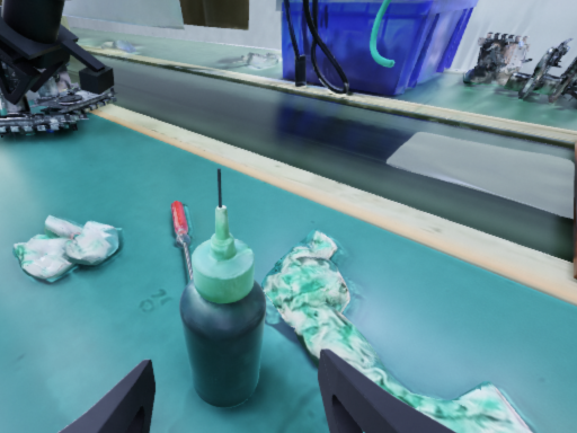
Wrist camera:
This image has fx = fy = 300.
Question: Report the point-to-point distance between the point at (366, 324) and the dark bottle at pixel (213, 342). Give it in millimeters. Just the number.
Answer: 115

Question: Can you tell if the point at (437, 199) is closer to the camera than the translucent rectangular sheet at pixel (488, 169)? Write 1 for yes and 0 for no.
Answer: 1

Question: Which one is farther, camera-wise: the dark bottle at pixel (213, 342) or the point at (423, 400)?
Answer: point at (423, 400)

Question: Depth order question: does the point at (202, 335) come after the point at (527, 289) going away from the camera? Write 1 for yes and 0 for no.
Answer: 0

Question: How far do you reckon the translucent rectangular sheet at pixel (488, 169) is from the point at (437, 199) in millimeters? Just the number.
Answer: 105

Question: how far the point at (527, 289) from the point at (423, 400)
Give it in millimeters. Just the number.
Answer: 135

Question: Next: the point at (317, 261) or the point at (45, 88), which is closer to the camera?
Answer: point at (317, 261)

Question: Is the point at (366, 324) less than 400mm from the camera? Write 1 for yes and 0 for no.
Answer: 1

